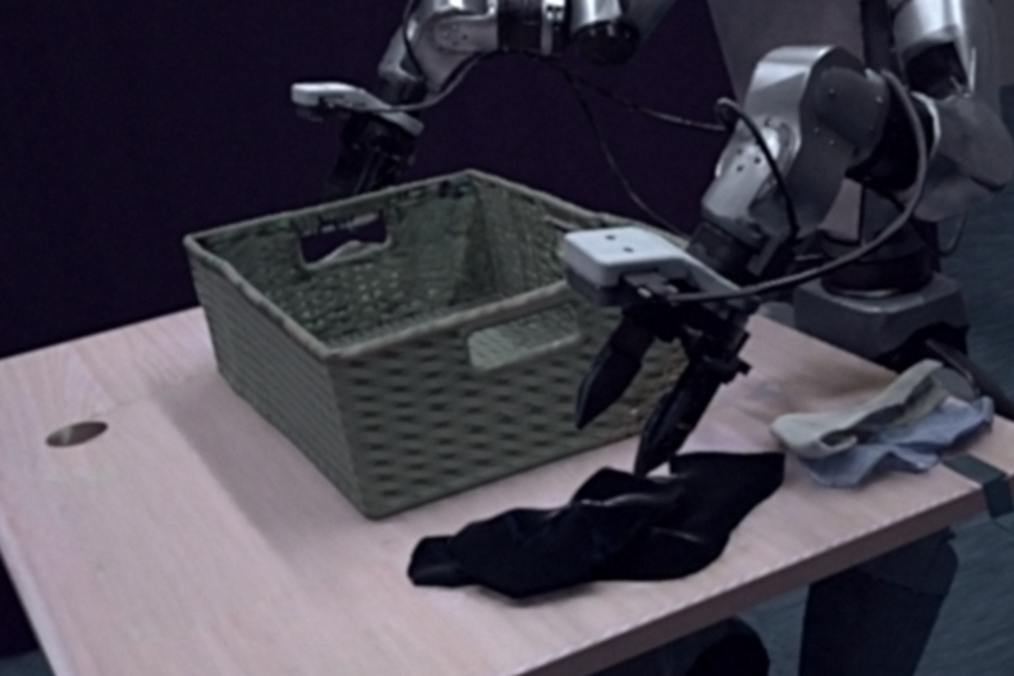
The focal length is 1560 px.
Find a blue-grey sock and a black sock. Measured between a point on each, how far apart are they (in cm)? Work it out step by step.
Blue-grey sock: pixel (929, 439), depth ≈ 98.7 cm
Black sock: pixel (579, 535), depth ≈ 89.7 cm
Difference in the image plane ≈ 22.3 cm
Depth difference = 98.7 − 89.7 = 9.0 cm
Straight-line distance = √(difference in the image plane² + depth difference²) = √(22.3² + 9.0²) = 24.0 cm
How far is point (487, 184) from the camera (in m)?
1.347
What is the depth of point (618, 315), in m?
1.049
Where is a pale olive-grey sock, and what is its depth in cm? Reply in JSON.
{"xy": [809, 434], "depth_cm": 98.4}
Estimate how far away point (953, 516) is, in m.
0.944
